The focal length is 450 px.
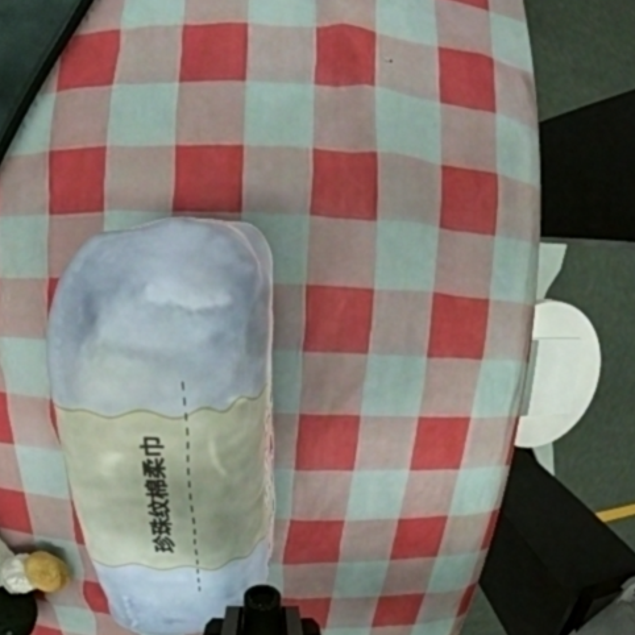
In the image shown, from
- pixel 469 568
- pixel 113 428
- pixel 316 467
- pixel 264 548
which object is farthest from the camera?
pixel 469 568

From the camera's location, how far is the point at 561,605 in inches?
14.52

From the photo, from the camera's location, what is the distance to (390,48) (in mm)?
246

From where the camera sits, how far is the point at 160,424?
0.508ft

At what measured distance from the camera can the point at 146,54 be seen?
0.23 meters

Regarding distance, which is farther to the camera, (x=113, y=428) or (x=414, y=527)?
(x=414, y=527)

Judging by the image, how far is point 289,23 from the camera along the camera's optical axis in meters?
0.24

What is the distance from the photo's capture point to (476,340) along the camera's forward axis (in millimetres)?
283

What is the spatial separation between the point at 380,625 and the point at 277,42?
1.471ft

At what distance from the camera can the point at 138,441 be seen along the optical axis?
0.510ft

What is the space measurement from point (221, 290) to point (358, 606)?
0.30 m

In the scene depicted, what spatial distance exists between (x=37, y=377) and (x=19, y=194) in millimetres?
123

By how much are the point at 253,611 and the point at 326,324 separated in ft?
0.57

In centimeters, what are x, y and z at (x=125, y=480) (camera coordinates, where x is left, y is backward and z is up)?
(7.6, -15.8, -6.5)

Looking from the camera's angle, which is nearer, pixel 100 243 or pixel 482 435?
pixel 100 243

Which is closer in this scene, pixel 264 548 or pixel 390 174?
pixel 264 548

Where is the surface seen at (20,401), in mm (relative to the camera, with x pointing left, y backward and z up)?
(203, -255, -55)

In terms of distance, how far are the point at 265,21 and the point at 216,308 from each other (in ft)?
0.65

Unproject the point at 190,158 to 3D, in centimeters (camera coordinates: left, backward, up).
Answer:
(7.3, -24.4, 9.5)

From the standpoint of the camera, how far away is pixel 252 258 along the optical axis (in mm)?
168

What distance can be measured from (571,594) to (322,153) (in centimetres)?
48.9

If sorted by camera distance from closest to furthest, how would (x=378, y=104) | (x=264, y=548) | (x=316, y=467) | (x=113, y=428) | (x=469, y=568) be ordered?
(x=113, y=428)
(x=264, y=548)
(x=378, y=104)
(x=316, y=467)
(x=469, y=568)

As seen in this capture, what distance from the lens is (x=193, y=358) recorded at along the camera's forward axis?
0.16 meters
